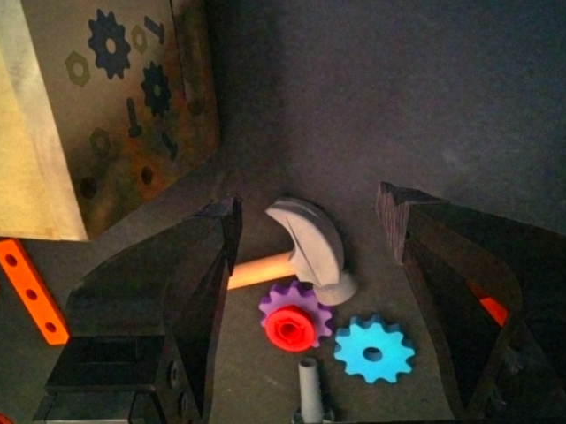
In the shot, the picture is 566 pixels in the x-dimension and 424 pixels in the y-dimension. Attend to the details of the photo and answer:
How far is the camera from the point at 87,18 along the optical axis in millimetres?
132

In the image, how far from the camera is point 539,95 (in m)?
0.199

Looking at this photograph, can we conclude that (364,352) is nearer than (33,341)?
Yes

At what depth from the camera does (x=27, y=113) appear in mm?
121

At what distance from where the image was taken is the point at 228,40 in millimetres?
222

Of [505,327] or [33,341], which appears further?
[33,341]

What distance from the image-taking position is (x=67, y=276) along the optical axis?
0.331 m

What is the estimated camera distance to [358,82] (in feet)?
0.707

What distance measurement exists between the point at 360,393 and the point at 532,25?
0.854ft

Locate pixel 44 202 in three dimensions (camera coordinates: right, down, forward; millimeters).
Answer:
(-84, -3, 134)

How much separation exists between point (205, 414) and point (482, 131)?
0.625ft

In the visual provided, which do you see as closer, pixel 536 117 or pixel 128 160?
pixel 128 160

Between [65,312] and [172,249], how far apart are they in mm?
27

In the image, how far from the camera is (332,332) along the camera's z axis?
11.33 inches

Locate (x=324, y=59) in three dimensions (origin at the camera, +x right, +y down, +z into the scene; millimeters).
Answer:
(22, -83, 215)

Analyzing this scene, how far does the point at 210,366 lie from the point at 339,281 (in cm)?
14.2

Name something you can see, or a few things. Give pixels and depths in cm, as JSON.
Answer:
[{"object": "light blue gear", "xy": [384, 366], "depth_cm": 27.7}, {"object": "red nut", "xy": [278, 328], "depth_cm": 26.9}, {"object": "grey toy", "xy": [312, 392], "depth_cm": 29.2}, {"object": "hammer", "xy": [312, 239], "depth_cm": 23.1}]

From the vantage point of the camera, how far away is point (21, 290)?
1.127 ft
